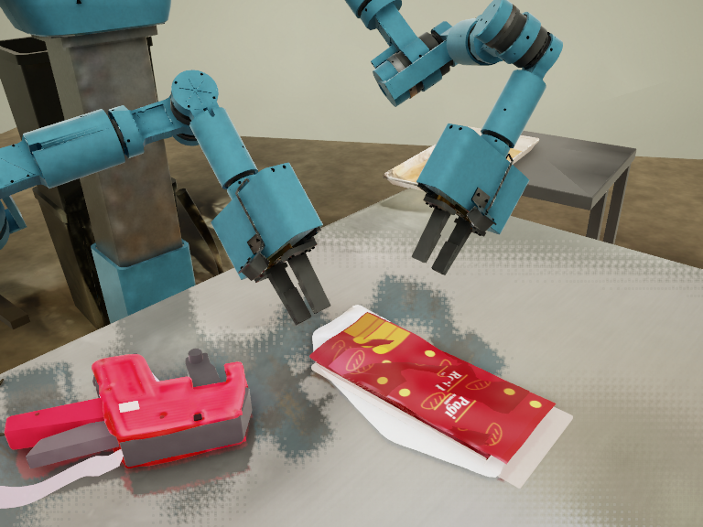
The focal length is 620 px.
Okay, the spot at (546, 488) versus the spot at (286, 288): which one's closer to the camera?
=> the spot at (546, 488)
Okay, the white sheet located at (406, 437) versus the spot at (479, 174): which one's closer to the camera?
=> the white sheet located at (406, 437)
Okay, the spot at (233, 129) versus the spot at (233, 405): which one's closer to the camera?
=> the spot at (233, 405)
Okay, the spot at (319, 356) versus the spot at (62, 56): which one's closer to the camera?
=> the spot at (319, 356)
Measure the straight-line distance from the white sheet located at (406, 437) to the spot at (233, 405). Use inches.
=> 7 inches
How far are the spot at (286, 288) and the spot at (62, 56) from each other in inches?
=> 21 inches
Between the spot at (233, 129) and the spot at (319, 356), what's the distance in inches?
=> 11 inches
